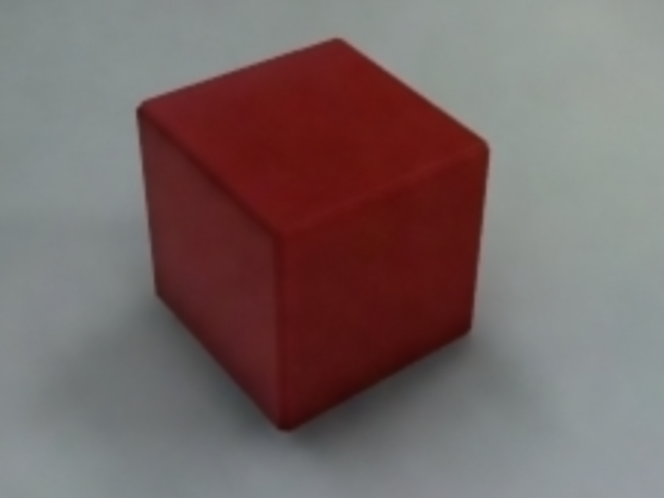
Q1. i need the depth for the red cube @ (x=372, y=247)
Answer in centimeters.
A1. Approximately 21 cm.

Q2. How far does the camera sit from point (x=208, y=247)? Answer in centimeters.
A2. Maybe 22 cm.

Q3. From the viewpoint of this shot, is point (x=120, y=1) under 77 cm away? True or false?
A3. true

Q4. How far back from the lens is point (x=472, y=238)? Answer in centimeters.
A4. I'd estimate 22 cm.

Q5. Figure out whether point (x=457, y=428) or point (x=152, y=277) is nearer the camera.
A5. Point (x=457, y=428) is closer to the camera.

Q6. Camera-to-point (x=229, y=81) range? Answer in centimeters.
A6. Somewhere near 23 cm.

